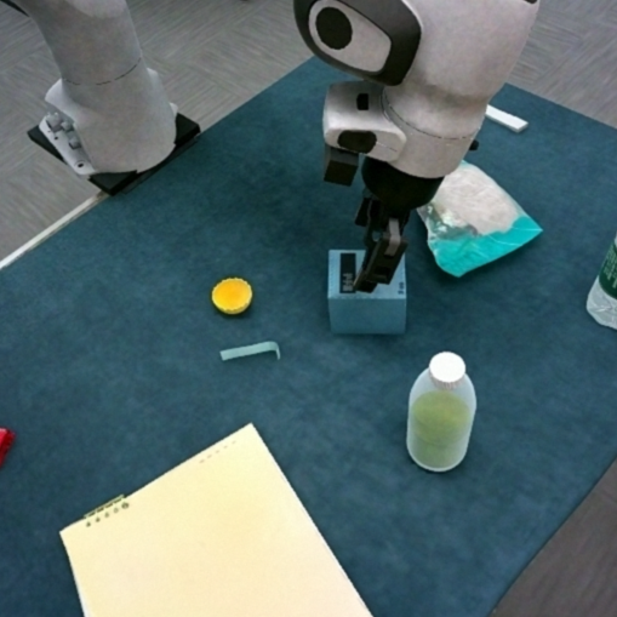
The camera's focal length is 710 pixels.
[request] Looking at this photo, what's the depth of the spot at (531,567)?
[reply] 1367 mm
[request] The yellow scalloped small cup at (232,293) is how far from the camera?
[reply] 869 mm
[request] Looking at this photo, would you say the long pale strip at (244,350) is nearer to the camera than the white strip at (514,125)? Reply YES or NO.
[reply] YES
